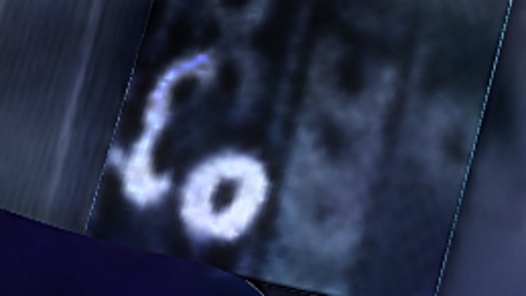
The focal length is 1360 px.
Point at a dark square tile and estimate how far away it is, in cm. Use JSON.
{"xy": [360, 106], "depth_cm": 29.9}
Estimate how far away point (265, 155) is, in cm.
30.0
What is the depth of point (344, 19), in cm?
30.4
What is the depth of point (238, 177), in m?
0.300
